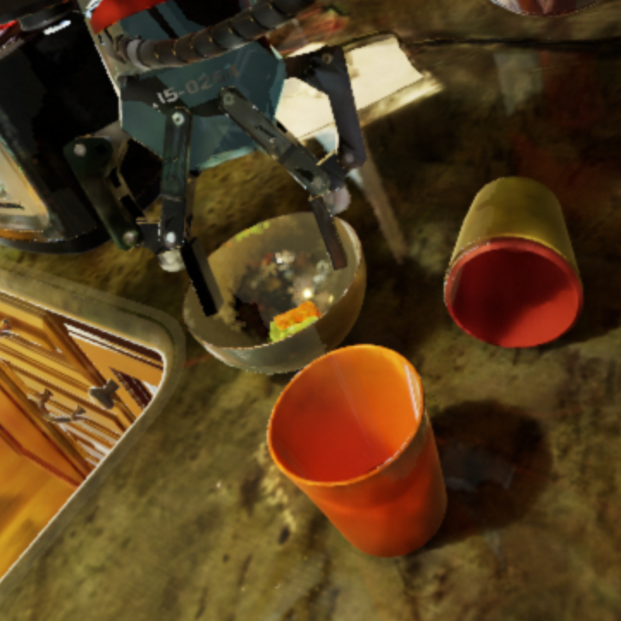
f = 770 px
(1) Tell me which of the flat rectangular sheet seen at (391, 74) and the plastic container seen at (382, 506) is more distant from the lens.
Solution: The flat rectangular sheet.
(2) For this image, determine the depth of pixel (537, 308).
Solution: About 45.8 cm.
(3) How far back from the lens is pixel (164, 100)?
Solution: About 35.0 cm.
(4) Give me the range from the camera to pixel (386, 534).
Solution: About 37.1 cm.
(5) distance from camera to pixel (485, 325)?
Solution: About 45.5 cm.
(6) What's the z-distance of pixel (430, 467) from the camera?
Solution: About 36.1 cm.
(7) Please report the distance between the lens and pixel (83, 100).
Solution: About 65.5 cm.
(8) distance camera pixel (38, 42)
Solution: About 62.1 cm.
